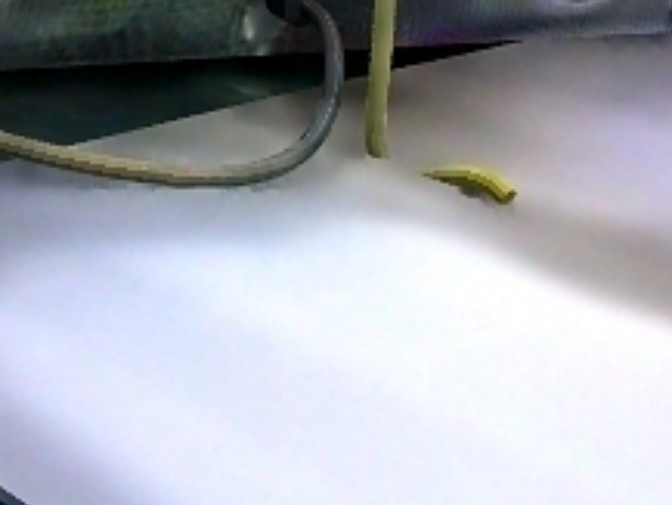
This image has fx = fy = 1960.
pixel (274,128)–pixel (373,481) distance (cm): 14.4
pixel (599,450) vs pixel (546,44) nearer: pixel (599,450)
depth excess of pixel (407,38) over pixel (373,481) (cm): 19.3
